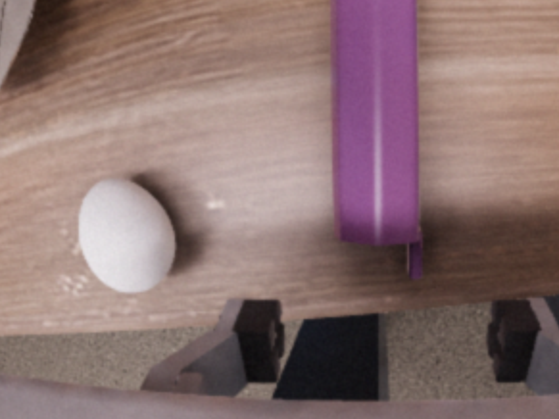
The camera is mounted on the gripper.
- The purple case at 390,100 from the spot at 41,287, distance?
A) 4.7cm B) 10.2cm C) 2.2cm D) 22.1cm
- D
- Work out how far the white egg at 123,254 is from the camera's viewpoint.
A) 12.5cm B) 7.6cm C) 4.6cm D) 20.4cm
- D
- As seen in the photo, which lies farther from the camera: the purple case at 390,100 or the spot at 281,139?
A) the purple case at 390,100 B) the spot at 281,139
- B
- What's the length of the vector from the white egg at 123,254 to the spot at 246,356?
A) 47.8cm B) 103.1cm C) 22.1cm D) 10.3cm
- D
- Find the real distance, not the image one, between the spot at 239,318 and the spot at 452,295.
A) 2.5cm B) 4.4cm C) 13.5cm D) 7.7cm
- C
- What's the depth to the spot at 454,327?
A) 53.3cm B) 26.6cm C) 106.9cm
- C
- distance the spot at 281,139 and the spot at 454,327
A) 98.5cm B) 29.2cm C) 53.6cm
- A
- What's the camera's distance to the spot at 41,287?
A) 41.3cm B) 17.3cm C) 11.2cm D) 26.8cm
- D
